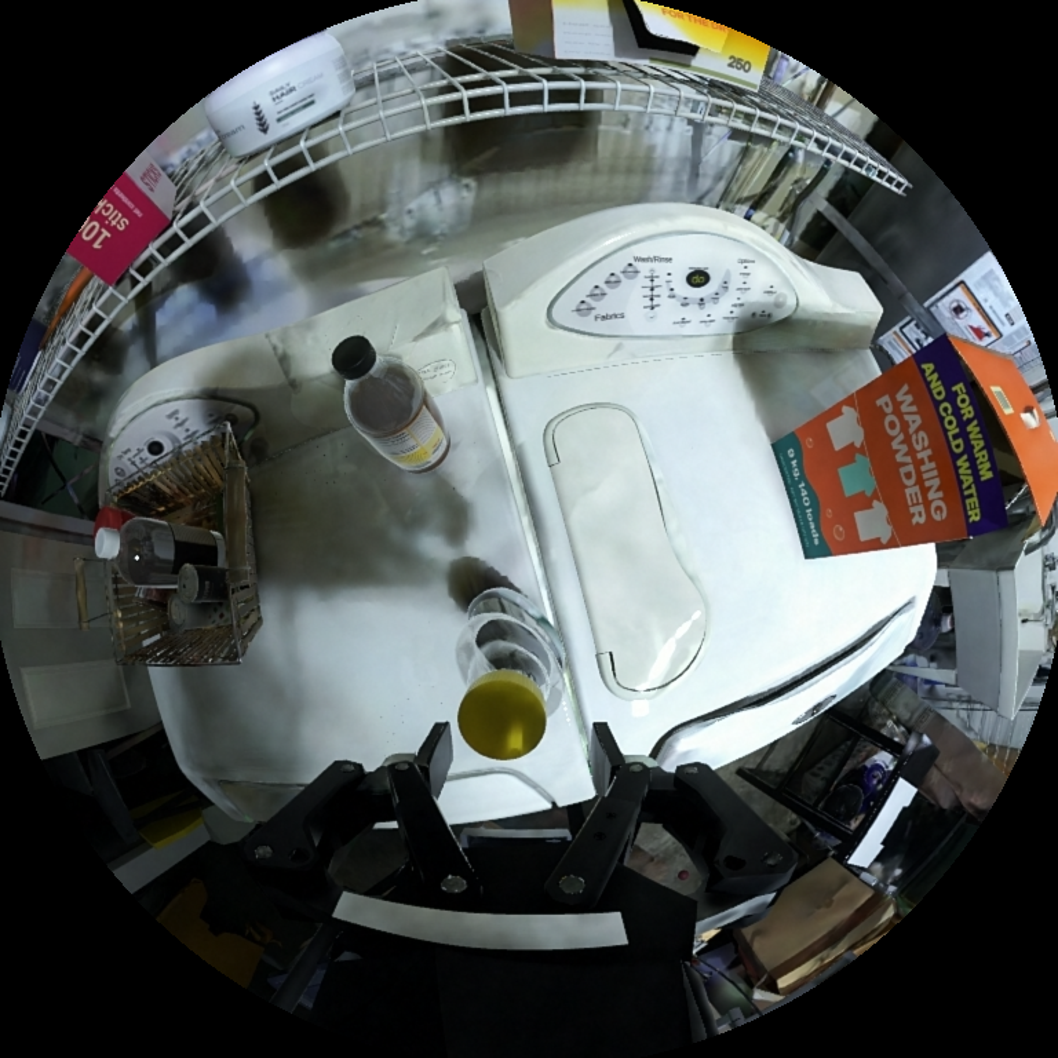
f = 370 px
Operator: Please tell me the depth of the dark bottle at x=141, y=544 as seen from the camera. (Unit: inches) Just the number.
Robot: 8.8
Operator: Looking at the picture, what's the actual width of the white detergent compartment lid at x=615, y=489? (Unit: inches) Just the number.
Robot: 3.9
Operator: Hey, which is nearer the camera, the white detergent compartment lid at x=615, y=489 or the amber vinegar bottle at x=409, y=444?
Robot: amber vinegar bottle
